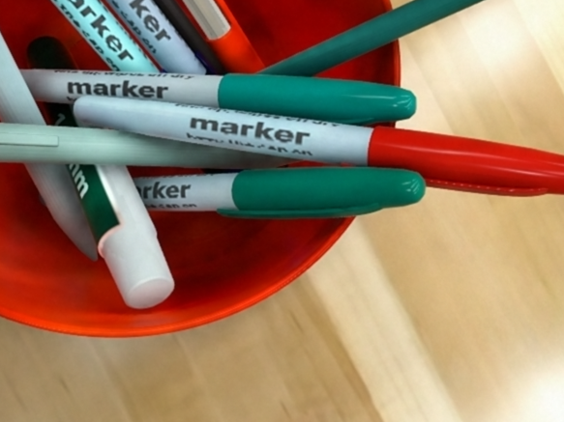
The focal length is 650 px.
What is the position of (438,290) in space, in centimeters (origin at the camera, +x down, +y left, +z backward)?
(3.1, -6.1, -24.8)

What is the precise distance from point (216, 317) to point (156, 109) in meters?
0.060

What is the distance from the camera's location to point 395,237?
249 millimetres

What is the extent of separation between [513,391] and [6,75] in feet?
0.676

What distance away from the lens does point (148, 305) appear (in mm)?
175

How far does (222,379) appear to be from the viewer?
9.40 inches

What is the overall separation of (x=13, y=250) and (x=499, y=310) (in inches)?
6.86

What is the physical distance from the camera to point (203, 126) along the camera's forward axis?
0.572 feet

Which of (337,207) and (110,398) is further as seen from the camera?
(110,398)

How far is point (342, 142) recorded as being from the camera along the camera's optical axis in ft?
0.525

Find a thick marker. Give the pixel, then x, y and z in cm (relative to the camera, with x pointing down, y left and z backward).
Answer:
[124,207], at (-0.1, 4.2, -18.1)

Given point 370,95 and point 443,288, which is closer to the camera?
point 370,95

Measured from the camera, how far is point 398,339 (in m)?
0.245

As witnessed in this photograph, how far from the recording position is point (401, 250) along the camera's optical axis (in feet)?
0.816

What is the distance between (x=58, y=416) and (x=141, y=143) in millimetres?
107

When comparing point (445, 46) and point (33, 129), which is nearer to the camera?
point (33, 129)

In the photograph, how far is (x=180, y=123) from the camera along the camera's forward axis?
0.580 ft

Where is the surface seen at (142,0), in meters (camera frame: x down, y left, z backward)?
(-0.061, 0.040, -0.191)
